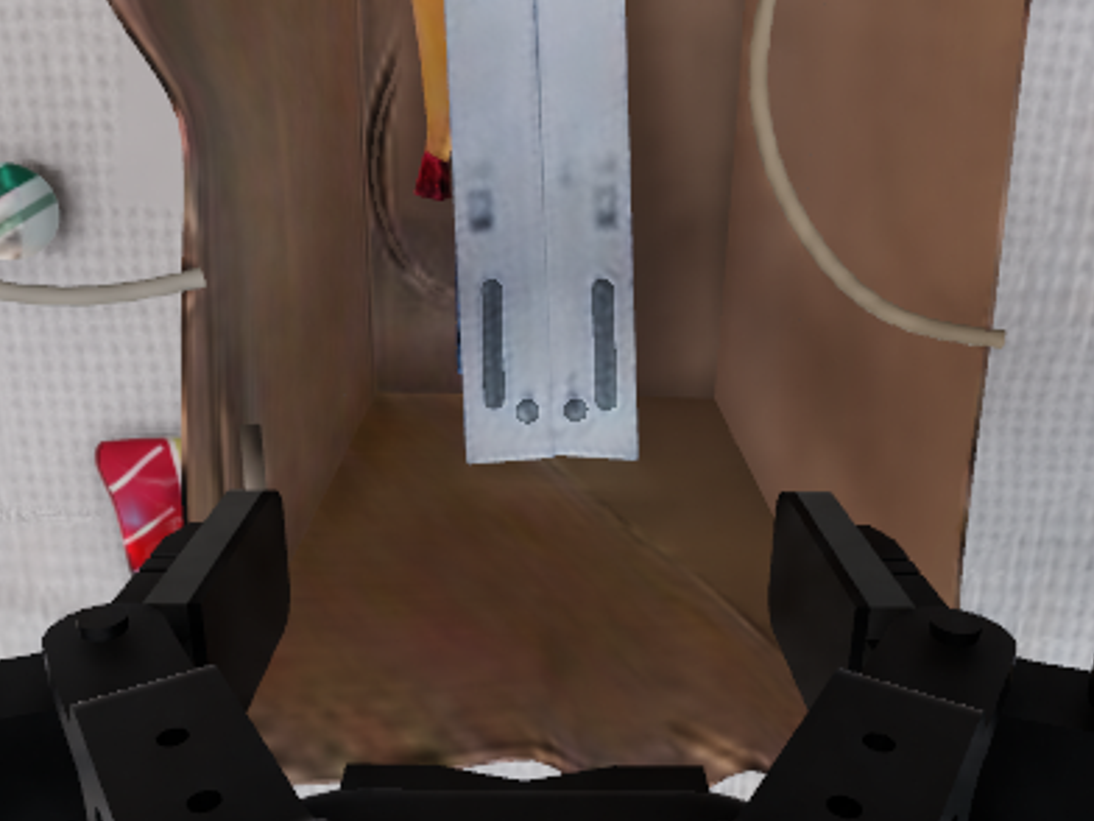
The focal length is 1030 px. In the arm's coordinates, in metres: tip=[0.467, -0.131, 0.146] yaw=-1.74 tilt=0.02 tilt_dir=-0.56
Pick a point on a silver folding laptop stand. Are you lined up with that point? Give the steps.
Silver folding laptop stand: pixel (523, 110)
Where the gripper would land: (526, 293)
Offset right in the picture ≈ -0.001 m
Offset up in the picture ≈ 0.060 m
Picture right, in the arm's axes = (cos(yaw), sin(yaw)) = (cos(-1.74), sin(-1.74)) = (-0.168, -0.986)
Picture up, in the arm's axes = (-sin(yaw), cos(yaw)) = (0.986, -0.168)
Move = offset right × picture right + offset up × picture up = -0.001 × (-0.168, -0.986) + 0.060 × (0.986, -0.168) = (0.059, -0.009) m
Goal = tip + move = (0.467, -0.131) + (0.059, -0.009) = (0.526, -0.140) m
Distance to move = √(0.059² + (-0.009)²) = 0.060 m
Lined up (within 0.02 m)? 0.060 ≥ 0.02, so no
